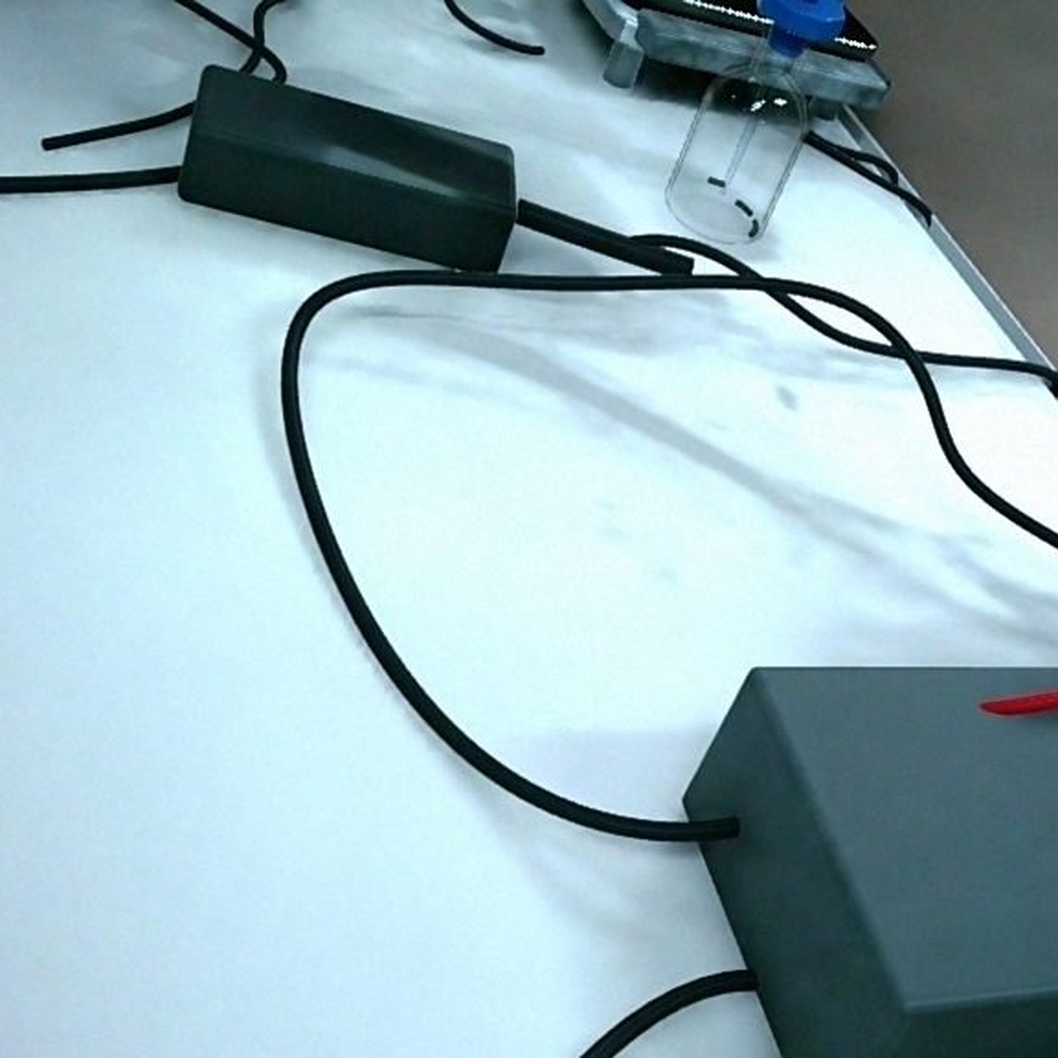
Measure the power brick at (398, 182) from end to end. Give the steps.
True size ~ 10.9 cm
Edges: (189, 130), (517, 212)
Size in pixels = sqrt((517 - 189)**2 + (212 - 130)**2) = 338 px
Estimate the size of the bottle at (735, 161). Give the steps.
True size ~ 8.1 cm
Edges: (705, 238), (782, 46)
Size in pixels = sqrt((782 - 705)**2 + (238 - 46)**2) = 207 px
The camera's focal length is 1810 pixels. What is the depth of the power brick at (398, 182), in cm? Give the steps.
Depth = focal length * true size / size in pixels = 1810 * 10.9 / 338 = 58.4 cm
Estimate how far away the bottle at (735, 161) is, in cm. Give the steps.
Depth = focal length * true size / size in pixels = 1810 * 8.1 / 207 = 70.8 cm
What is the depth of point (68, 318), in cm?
53.6
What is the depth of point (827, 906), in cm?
41.6
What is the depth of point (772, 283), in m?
0.60
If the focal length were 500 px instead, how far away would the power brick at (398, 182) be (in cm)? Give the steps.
Depth = focal length * true size / size in pixels = 500 * 10.9 / 338 = 16.1 cm
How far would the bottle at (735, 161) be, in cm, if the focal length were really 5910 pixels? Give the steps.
Depth = focal length * true size / size in pixels = 5910 * 8.1 / 207 = 231.3 cm
